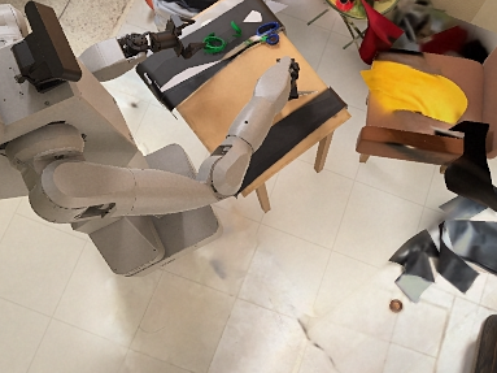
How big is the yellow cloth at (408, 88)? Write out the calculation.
Actual size ≈ 51.1 cm
Endpoints: (360, 74), (467, 106)
Size in the image = sqrt((467 - 360)^2 + (106 - 74)^2) = 112 px
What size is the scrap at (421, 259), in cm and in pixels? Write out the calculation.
Actual size ≈ 23.5 cm
Endpoints: (404, 242), (437, 274)
Size in the image = sqrt((437 - 404)^2 + (274 - 242)^2) = 46 px
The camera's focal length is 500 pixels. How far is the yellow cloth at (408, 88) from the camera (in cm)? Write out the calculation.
Depth = focal length * actual size / size in the image = 500 * 51.1 / 112 = 228.1 cm
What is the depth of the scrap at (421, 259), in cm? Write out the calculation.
Depth = focal length * actual size / size in the image = 500 * 23.5 / 46 = 255.4 cm
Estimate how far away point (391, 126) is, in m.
2.26
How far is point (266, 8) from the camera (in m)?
1.92
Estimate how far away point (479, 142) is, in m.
2.08
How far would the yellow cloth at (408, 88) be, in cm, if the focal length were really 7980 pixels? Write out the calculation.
Depth = focal length * actual size / size in the image = 7980 * 51.1 / 112 = 3640.9 cm
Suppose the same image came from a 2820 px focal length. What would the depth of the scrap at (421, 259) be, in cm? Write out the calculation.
Depth = focal length * actual size / size in the image = 2820 * 23.5 / 46 = 1440.7 cm
